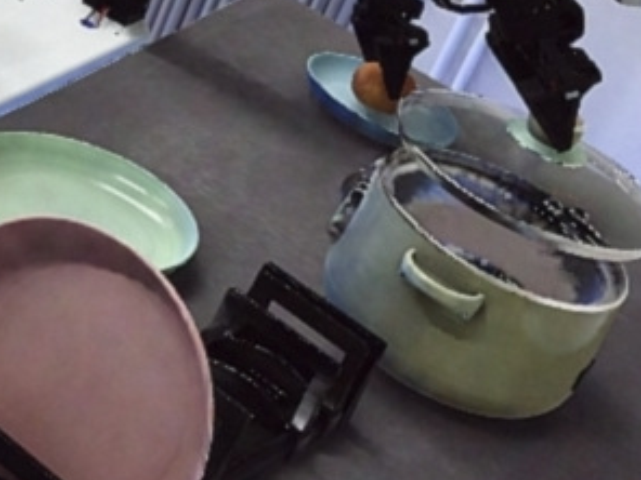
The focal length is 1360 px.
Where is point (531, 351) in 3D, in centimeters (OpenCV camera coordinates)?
(16.8, 8.9, 107.3)

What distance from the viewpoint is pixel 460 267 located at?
3.442ft

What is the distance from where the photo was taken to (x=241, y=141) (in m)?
1.405

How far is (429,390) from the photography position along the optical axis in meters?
1.091

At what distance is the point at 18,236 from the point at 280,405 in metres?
0.308

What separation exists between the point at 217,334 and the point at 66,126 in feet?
1.166

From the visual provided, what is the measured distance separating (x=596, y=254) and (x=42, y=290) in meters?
0.418

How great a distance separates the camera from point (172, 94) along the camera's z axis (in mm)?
1432

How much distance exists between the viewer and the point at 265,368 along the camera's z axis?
1024 mm

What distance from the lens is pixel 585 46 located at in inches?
96.36

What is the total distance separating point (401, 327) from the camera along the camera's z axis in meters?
1.081

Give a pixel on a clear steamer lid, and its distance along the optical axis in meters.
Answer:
(611, 204), 1.029 meters

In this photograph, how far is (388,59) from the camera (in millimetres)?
1553

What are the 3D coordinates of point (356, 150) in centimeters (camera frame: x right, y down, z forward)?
(4.0, -10.0, 151.5)

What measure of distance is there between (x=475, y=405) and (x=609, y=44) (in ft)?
4.856
